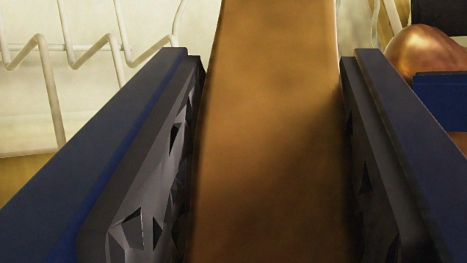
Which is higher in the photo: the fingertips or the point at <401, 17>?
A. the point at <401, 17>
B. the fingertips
A

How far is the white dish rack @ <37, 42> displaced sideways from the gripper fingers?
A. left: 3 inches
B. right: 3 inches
A

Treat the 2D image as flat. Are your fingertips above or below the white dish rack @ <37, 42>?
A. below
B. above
A

